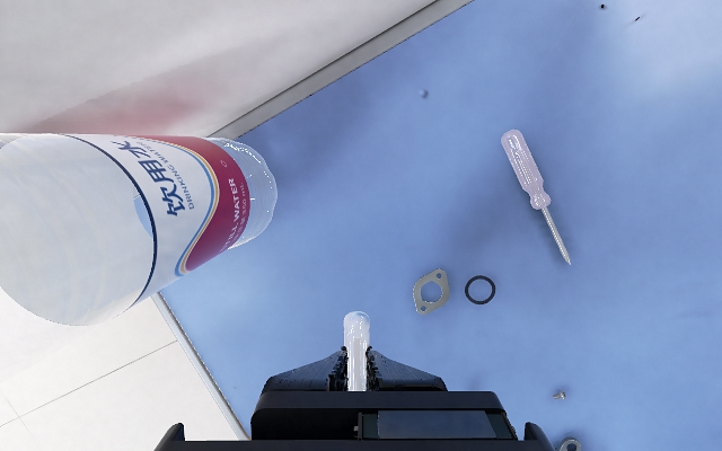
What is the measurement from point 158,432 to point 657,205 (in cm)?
142.3

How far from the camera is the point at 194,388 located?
3.895ft

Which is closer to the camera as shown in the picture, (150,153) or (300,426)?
(300,426)

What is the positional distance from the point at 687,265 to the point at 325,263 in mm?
203

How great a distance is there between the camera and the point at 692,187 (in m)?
0.22

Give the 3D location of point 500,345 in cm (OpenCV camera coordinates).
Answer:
(8.4, 7.3, 24.7)

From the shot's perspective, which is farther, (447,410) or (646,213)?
(646,213)

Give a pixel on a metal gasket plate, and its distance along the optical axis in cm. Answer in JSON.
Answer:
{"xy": [443, 283], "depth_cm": 24.1}

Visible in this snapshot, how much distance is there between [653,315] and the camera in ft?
0.77

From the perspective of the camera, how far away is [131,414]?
4.040 ft

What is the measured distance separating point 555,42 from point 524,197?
0.08m

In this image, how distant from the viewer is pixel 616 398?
0.24 meters

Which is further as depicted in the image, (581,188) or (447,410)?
(581,188)

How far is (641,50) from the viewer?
0.21 m

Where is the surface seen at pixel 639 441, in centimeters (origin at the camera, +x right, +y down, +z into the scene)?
(17.0, 13.2, 24.9)

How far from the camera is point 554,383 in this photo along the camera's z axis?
0.25 meters

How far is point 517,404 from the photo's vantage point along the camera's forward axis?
0.832 feet

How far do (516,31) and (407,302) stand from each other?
161 mm
